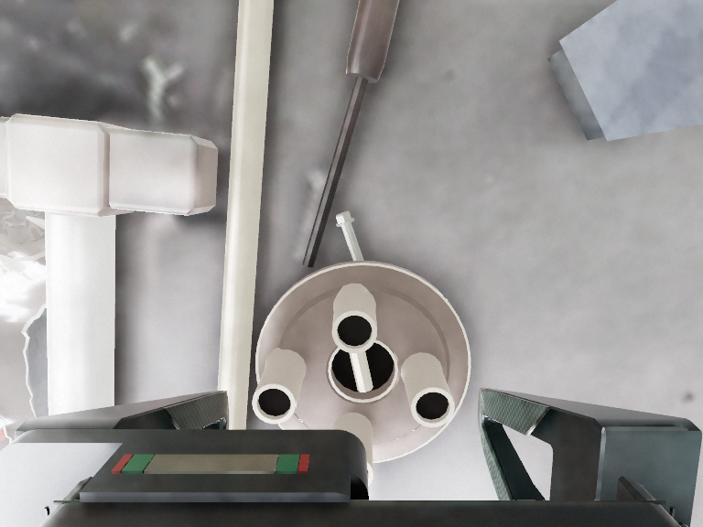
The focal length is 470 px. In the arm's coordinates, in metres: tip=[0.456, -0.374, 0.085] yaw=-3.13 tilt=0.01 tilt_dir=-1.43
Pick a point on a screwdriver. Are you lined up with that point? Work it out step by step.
Screwdriver: pixel (363, 49)
Where the gripper would land: (354, 374)
Gap right in the picture ≈ 0.004 m
Gap up in the picture ≈ 0.132 m
Picture right, in the arm's axes = (cos(yaw), sin(yaw)) = (cos(-3.13), sin(-3.13)) = (-1.000, -0.012)
Picture up, in the arm's axes = (-sin(yaw), cos(yaw)) = (0.012, -1.000)
Move = gap right × picture right + gap up × picture up = 0.004 × (-1.000, -0.012) + 0.132 × (0.012, -1.000) = (-0.002, -0.132) m
Goal = tip + move = (0.456, -0.374) + (-0.002, -0.132) = (0.454, -0.506) m
Length of the move = √((-0.002)² + (-0.132)²) = 0.132 m
Lined up (within 0.02 m)? 0.132 ≥ 0.02, so no
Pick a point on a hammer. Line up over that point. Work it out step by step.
Hammer: pixel (89, 185)
Where the gripper would land: (354, 374)
Gap right in the picture ≈ -0.096 m
Gap up in the picture ≈ 0.082 m
Picture right, in the arm's axes = (cos(yaw), sin(yaw)) = (cos(-3.13), sin(-3.13)) = (-1.000, -0.012)
Picture up, in the arm's axes = (-sin(yaw), cos(yaw)) = (0.012, -1.000)
Move = gap right × picture right + gap up × picture up = -0.096 × (-1.000, -0.012) + 0.082 × (0.012, -1.000) = (0.097, -0.081) m
Goal = tip + move = (0.456, -0.374) + (0.097, -0.081) = (0.553, -0.455) m
Length of the move = √(0.097² + (-0.081)²) = 0.126 m
Lined up before the move (within 0.02 m)? 0.126 ≥ 0.02, so no
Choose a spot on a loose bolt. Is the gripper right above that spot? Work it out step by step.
Loose bolt: pixel (350, 236)
Where the gripper would land: (354, 374)
Gap right in the picture ≈ -0.002 m
Gap up in the picture ≈ 0.060 m
Picture right, in the arm's axes = (cos(yaw), sin(yaw)) = (cos(-3.13), sin(-3.13)) = (-1.000, -0.012)
Picture up, in the arm's axes = (-sin(yaw), cos(yaw)) = (0.012, -1.000)
Move = gap right × picture right + gap up × picture up = -0.002 × (-1.000, -0.012) + 0.060 × (0.012, -1.000) = (0.003, -0.060) m
Goal = tip + move = (0.456, -0.374) + (0.003, -0.060) = (0.459, -0.434) m
Length of the move = √(0.003² + (-0.060)²) = 0.060 m
Lined up (within 0.02 m)? 0.060 ≥ 0.02, so no
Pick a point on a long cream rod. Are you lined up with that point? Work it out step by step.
Long cream rod: pixel (251, 175)
Where the gripper would land: (354, 374)
Gap right in the picture ≈ -0.041 m
Gap up in the picture ≈ 0.085 m
Picture right, in the arm's axes = (cos(yaw), sin(yaw)) = (cos(-3.13), sin(-3.13)) = (-1.000, -0.012)
Picture up, in the arm's axes = (-sin(yaw), cos(yaw)) = (0.012, -1.000)
Move = gap right × picture right + gap up × picture up = -0.041 × (-1.000, -0.012) + 0.085 × (0.012, -1.000) = (0.042, -0.085) m
Goal = tip + move = (0.456, -0.374) + (0.042, -0.085) = (0.498, -0.459) m
Length of the move = √(0.042² + (-0.085)²) = 0.095 m
Lined up (within 0.02 m)? 0.095 ≥ 0.02, so no
